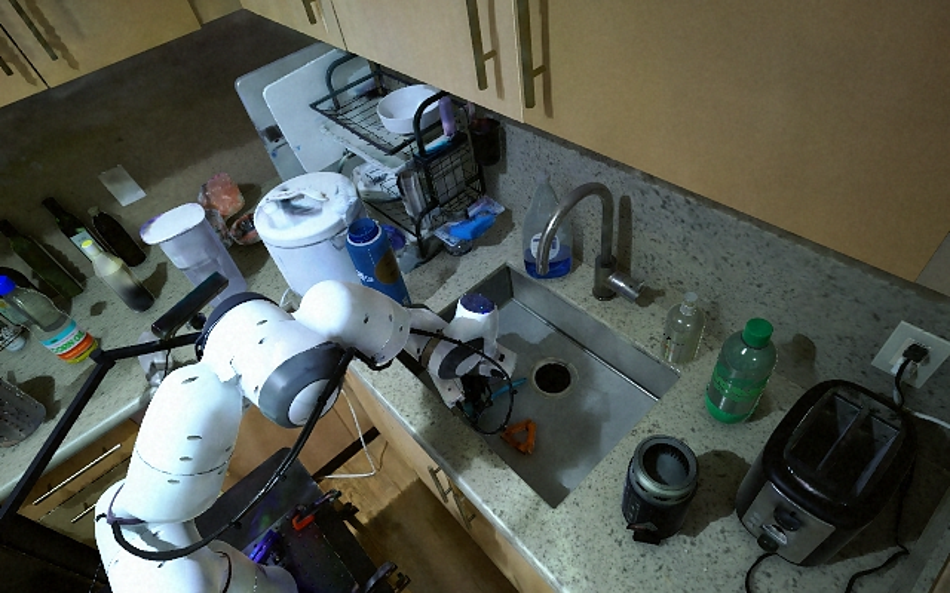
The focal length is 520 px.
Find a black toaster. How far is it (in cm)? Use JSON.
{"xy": [839, 460], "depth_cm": 84.7}
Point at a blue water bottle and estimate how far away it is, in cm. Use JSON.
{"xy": [373, 243], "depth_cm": 110.3}
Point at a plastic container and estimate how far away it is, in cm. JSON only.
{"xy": [180, 224], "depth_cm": 125.1}
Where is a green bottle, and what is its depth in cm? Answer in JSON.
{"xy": [736, 389], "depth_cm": 88.9}
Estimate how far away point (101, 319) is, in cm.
145.2
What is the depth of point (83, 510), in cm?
131.0
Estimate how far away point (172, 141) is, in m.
1.56
